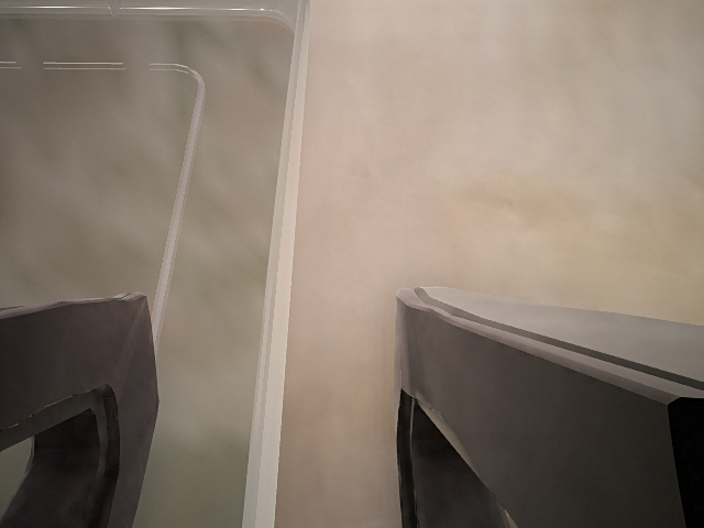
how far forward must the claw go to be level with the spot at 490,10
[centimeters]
Estimated 7.7 centimeters.
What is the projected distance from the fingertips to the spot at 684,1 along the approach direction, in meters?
That'd be 0.079 meters.
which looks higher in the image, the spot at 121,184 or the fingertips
The spot at 121,184 is higher in the image.
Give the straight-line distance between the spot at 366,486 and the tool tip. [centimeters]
Around 2.9 centimeters to the spot at 366,486.
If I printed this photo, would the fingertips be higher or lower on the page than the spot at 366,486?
In the photo, the fingertips appear higher than the spot at 366,486.
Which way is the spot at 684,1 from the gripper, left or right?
Confirmed: right.
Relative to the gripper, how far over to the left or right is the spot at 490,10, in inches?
It's 1.4 inches to the right.
